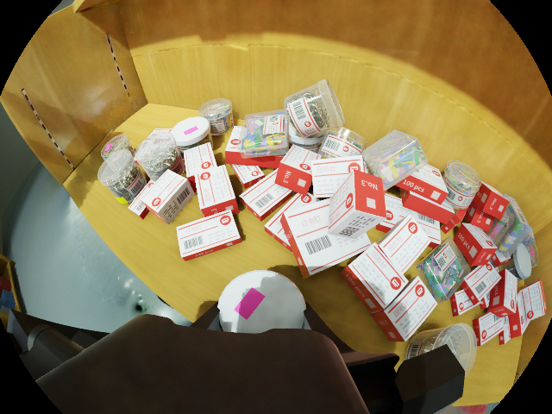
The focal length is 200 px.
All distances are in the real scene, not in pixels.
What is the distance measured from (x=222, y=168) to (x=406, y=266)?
0.219 metres

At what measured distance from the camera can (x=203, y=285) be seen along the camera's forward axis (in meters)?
0.181

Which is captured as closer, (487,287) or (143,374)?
(143,374)

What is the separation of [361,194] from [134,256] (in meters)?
0.244

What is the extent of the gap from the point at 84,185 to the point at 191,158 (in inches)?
9.58

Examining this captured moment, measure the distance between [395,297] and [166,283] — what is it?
0.220m

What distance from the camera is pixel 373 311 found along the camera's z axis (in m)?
0.159

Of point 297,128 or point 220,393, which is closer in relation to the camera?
point 220,393

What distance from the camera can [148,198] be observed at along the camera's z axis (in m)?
0.202

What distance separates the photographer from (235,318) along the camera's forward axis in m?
0.116

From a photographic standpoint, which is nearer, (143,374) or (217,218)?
(143,374)

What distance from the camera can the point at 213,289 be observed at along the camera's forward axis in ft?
0.590

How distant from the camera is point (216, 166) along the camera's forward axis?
22.8 centimetres

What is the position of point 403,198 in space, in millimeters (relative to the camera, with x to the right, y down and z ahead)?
(157, -10, 219)

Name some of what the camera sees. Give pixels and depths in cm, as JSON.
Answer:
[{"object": "deep clear case", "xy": [504, 244], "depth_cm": 14.3}]

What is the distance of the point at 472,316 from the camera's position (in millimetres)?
143

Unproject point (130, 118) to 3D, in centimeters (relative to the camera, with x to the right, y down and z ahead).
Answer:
(-34.5, -21.0, 36.9)

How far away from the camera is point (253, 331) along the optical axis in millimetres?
112
